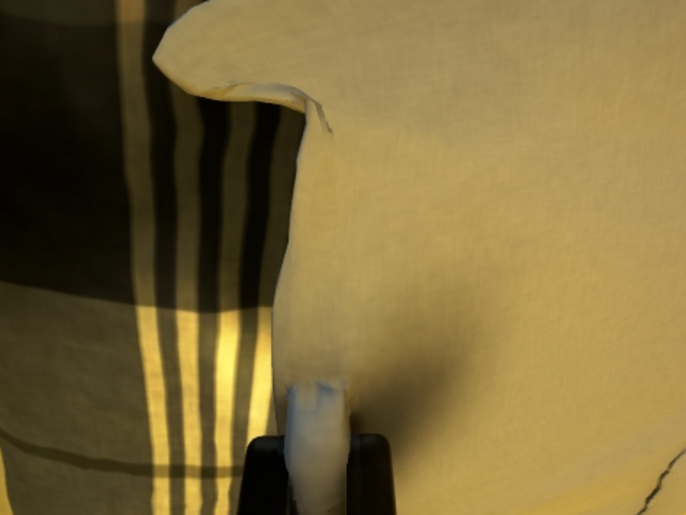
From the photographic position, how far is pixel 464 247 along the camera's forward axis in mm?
87

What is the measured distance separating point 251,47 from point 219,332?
12.8cm

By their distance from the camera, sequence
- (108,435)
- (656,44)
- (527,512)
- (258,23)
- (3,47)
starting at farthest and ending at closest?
(108,435), (527,512), (3,47), (656,44), (258,23)

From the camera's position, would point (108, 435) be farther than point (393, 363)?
Yes

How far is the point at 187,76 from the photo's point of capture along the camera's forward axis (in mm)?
61

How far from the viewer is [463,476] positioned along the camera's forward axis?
0.397 feet

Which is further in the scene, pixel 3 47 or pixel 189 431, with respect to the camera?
pixel 189 431

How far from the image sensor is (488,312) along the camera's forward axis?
0.097 m

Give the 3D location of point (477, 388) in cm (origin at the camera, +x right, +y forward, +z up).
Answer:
(2.3, 10.7, -2.2)

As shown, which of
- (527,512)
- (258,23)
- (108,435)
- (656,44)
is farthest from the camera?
(108,435)

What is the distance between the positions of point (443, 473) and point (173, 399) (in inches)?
4.33

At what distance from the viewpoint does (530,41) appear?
75mm

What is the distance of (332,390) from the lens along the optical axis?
85mm

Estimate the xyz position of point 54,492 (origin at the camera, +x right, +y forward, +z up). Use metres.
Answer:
(-0.104, 0.225, -0.085)

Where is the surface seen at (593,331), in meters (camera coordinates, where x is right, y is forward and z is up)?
(0.046, 0.114, -0.014)

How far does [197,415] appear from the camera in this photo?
20.4 centimetres

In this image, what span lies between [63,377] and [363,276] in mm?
145

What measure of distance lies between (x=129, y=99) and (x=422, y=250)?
0.084 m

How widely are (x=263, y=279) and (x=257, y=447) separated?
8.8 cm

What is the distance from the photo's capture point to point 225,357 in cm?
18.6

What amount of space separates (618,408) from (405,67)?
0.100 m

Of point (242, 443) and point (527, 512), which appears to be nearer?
point (527, 512)

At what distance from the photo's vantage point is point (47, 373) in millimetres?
189
